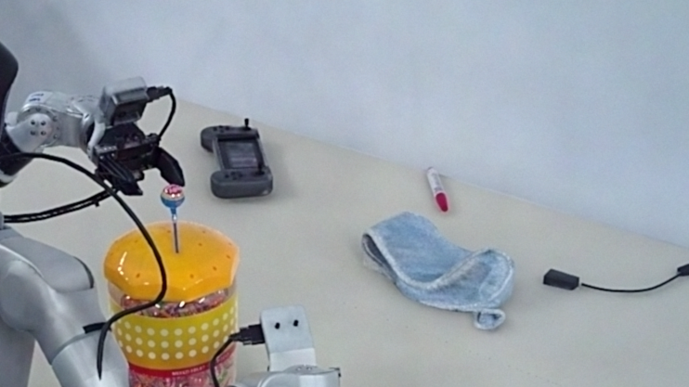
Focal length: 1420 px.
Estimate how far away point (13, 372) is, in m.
1.442
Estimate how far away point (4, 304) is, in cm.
135.2
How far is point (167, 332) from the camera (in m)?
1.552
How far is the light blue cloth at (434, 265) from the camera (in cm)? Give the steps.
Real size ≈ 21.5 cm
Opposite edges: (362, 234), (508, 297)
Apparent size = √((508 - 362)² + (297 - 234)²) = 159 px
Distance = focal length × real size / apparent size = 1420 × 21.5 / 159 = 192.0 cm
